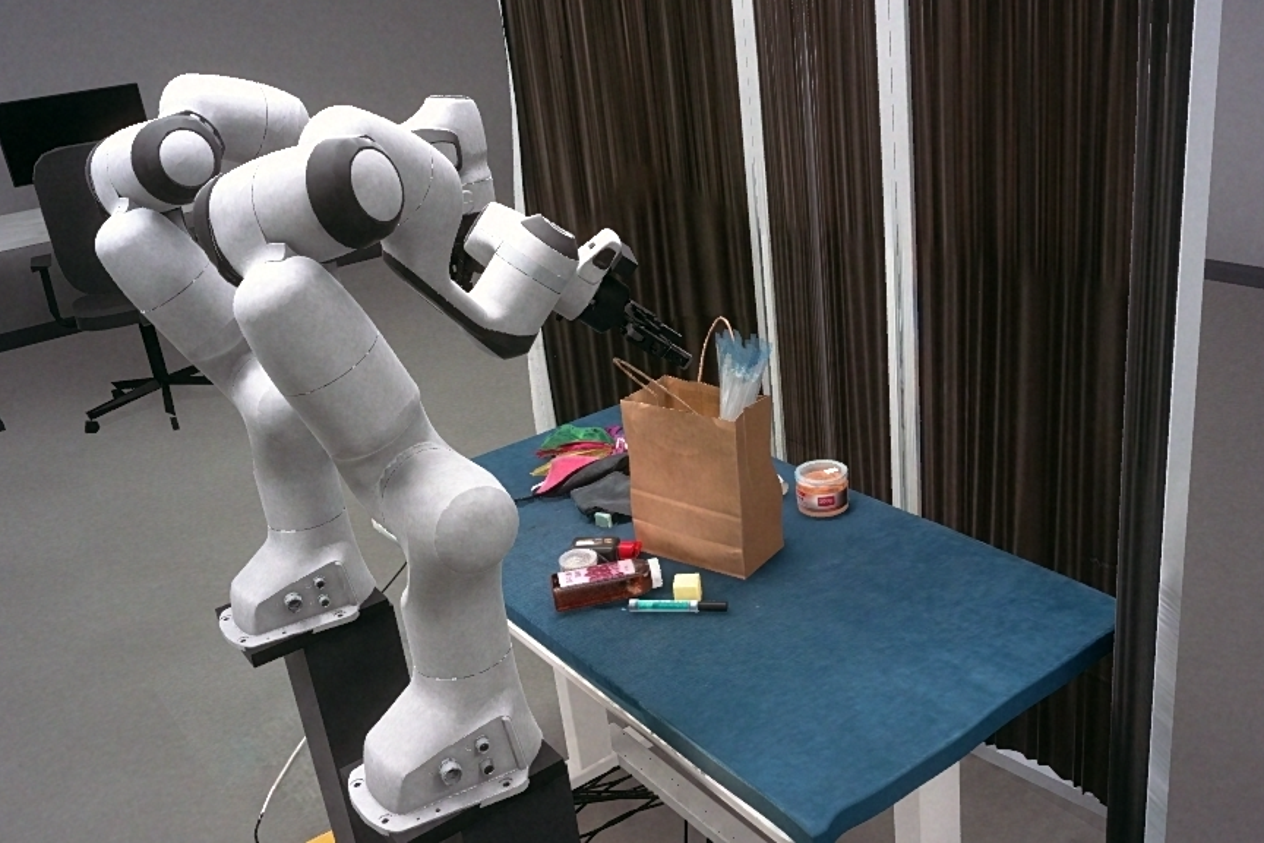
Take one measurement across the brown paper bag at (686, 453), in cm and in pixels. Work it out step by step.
True size ≈ 21.7 cm
Opposite edges: (629, 461), (770, 443)
Size in the image = √((770 - 629)² + (461 - 443)²) = 142 px
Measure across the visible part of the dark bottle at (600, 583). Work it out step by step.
True size ≈ 14.4 cm
Opposite edges: (551, 593), (650, 574)
Size in the image = √((650 - 551)² + (593 - 574)²) = 101 px
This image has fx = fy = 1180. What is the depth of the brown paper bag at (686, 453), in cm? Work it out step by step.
Distance = focal length × true size / size in the image = 1180 × 21.7 / 142 = 180.3 cm
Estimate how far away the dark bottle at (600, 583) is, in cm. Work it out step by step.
Distance = focal length × true size / size in the image = 1180 × 14.4 / 101 = 168.2 cm
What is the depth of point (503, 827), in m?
1.337
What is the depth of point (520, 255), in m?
1.437
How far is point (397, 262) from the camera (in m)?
1.304
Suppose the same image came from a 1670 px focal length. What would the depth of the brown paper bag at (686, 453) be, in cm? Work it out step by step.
Distance = focal length × true size / size in the image = 1670 × 21.7 / 142 = 255.2 cm
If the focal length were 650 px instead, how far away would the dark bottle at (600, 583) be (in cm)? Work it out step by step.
Distance = focal length × true size / size in the image = 650 × 14.4 / 101 = 92.7 cm
